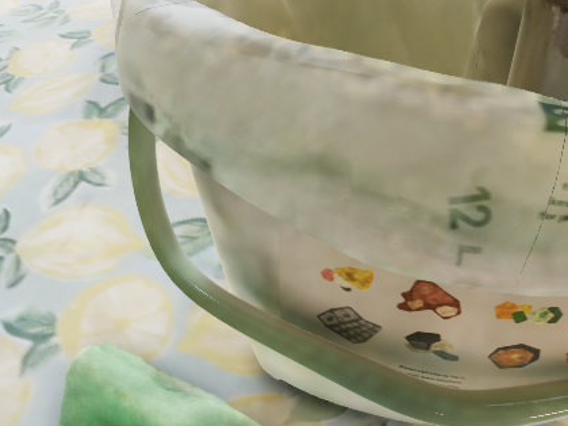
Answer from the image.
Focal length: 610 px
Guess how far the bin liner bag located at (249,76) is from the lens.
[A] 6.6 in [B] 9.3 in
[A] 6.6 in

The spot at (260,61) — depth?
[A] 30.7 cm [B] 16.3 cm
[B] 16.3 cm

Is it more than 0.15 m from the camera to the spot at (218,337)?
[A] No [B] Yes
[B] Yes

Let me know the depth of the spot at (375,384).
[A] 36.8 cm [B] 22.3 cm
[B] 22.3 cm

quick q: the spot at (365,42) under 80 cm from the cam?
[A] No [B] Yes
[B] Yes

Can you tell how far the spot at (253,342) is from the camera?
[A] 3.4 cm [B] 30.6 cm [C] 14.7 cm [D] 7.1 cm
[B] 30.6 cm

